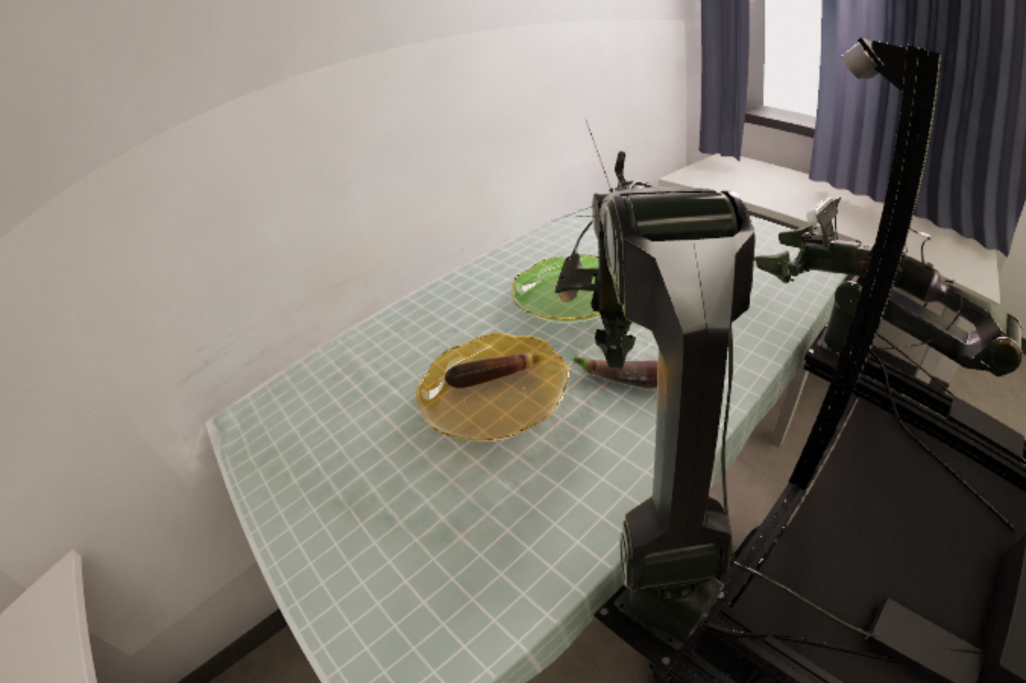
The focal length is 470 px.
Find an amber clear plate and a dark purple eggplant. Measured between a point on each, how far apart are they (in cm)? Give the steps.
Amber clear plate: at (450, 407), depth ≈ 76.0 cm
Dark purple eggplant: at (501, 368), depth ≈ 78.0 cm
Difference across the image ≈ 10.6 cm
Depth difference = 78.0 - 76.0 = 2.0 cm
Distance = sqrt(difference across the image^2 + depth difference^2) = sqrt(10.6^2 + 2.0^2) = 10.8 cm
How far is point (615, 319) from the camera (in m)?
0.636
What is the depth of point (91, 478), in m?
0.636
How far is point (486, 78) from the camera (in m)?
0.950
